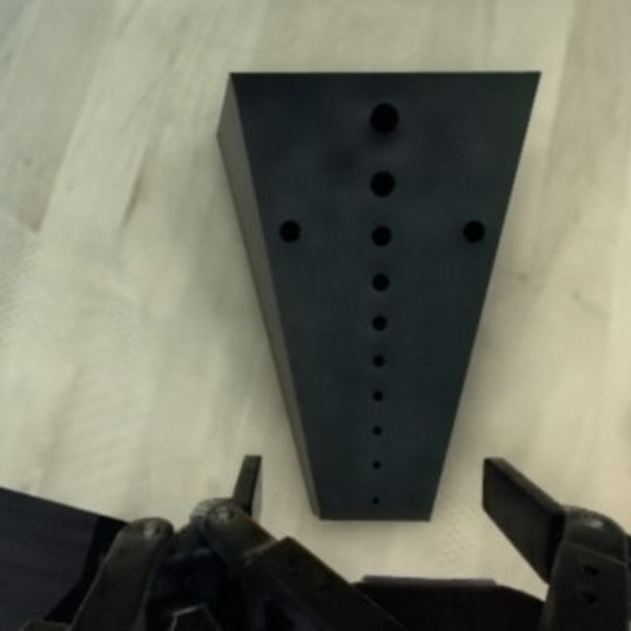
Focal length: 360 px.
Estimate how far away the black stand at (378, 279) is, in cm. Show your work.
Actual span ~ 19.1 cm
Opposite edges: (378, 72), (378, 520)
Span in the image = 520 - 72 = 448 px
Distance = focal length * actual span / span in the image = 360 * 19.1 / 448 = 15.3 cm
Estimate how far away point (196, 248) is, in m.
0.190
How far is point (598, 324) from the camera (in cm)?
18.2
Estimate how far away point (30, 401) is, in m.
0.181
